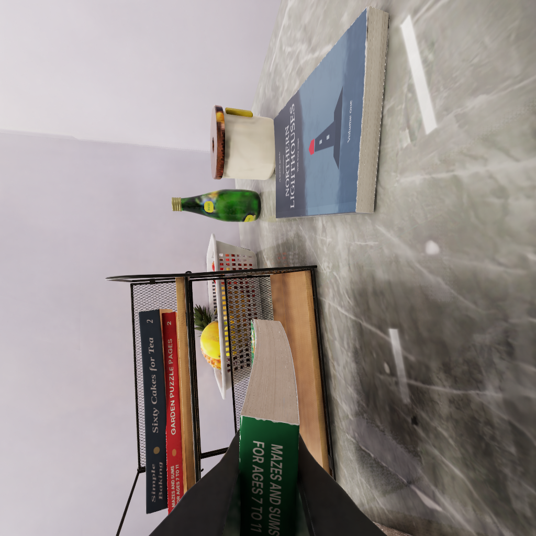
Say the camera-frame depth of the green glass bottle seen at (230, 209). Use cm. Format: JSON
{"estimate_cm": 50.5}

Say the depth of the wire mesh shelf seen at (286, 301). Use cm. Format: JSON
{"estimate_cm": 38.1}

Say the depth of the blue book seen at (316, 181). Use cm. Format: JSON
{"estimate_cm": 26.5}

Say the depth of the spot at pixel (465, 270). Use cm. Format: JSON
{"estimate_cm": 14.4}

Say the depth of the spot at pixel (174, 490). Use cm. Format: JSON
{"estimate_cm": 24.5}

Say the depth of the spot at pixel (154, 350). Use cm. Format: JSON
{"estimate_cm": 26.6}

